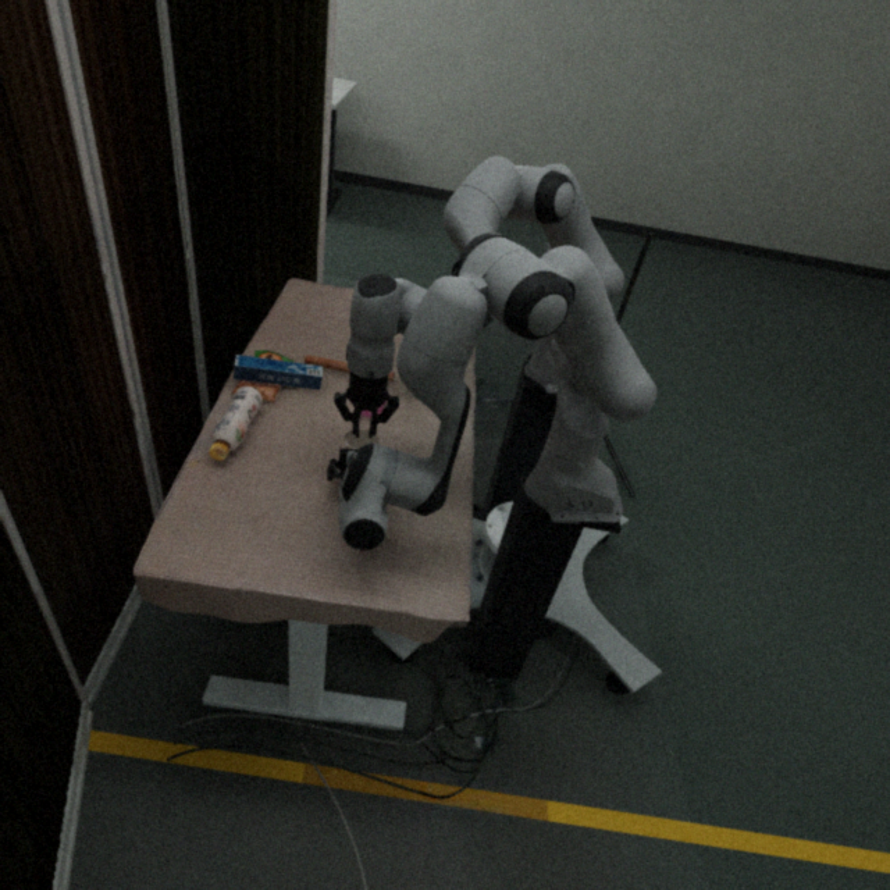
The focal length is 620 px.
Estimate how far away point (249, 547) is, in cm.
116.9
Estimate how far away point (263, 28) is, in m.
1.689
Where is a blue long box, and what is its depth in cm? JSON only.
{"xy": [267, 374], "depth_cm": 152.5}
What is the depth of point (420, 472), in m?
1.072
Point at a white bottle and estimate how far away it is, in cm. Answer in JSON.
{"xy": [237, 430], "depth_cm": 133.4}
